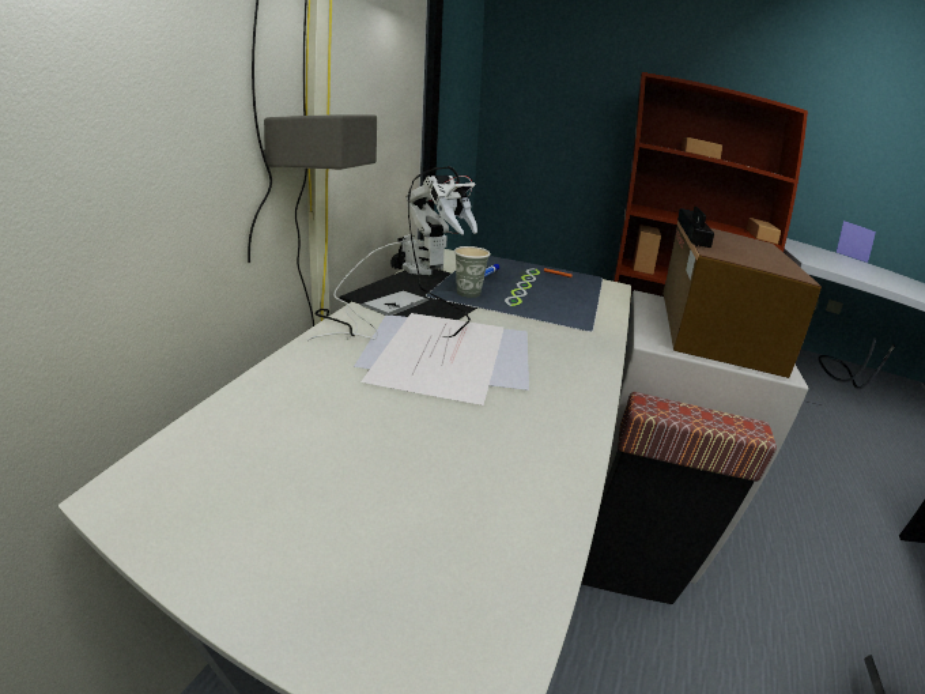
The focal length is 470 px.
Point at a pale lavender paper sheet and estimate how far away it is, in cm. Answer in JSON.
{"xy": [510, 342], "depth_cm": 86.6}
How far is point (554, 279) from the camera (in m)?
1.20
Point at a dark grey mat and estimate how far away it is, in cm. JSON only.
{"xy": [536, 287], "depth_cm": 113.6}
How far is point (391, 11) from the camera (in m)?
1.02
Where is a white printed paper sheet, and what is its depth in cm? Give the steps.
Position in the image: (452, 364)
Opposite edges: (386, 346), (493, 366)
Apparent size = √((493 - 386)² + (366 - 346)²) = 109 px
Actual size ≈ 19.4 cm
Depth = focal length · actual size / apparent size = 470 · 19.4 / 109 = 83.7 cm
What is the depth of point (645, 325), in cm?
102.1
